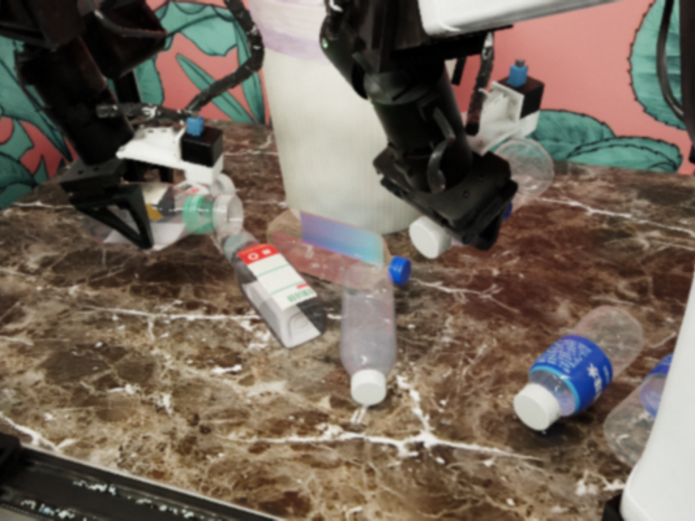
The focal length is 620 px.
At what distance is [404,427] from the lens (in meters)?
0.574

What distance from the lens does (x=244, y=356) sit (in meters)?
0.657

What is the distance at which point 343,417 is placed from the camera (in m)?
0.587

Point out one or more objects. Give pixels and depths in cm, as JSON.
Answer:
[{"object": "clear plastic bottle", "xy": [187, 218], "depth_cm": 62.1}]

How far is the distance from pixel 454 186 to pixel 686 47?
298 millimetres

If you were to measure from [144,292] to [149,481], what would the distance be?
269mm

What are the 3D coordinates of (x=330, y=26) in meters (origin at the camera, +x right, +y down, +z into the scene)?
(-0.010, -0.145, 0.387)

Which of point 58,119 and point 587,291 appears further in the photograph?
point 587,291

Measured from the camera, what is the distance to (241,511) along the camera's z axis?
0.512 m

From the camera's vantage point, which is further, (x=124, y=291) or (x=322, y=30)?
(x=124, y=291)

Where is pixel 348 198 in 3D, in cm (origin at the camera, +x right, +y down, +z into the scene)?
(0.2, -7.8, 78.5)

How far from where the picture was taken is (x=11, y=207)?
0.929 meters

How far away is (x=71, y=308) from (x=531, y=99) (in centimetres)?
55.4

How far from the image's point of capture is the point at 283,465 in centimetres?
54.6

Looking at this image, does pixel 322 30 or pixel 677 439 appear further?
pixel 322 30

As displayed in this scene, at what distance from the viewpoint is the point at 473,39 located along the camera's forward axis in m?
0.414

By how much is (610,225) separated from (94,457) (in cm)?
67.5

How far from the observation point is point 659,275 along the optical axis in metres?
0.740
